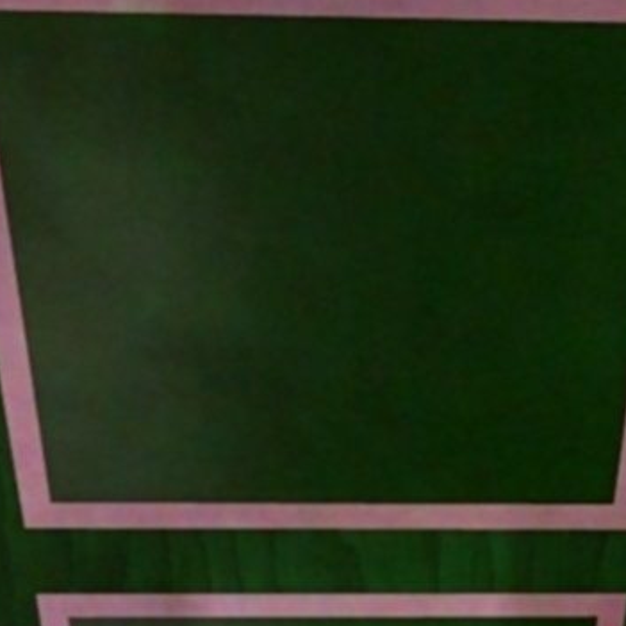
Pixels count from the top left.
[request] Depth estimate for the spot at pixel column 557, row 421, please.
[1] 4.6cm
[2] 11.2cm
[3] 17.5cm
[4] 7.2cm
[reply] [4] 7.2cm
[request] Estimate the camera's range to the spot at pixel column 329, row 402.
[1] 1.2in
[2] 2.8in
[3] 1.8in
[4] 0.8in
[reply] [2] 2.8in
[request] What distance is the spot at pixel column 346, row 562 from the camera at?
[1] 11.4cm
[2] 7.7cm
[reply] [2] 7.7cm
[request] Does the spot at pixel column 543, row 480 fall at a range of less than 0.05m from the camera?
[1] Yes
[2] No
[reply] [2] No
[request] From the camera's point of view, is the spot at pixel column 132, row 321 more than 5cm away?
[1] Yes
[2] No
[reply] [1] Yes
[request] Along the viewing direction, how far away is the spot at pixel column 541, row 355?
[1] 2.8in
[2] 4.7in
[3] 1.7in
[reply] [1] 2.8in
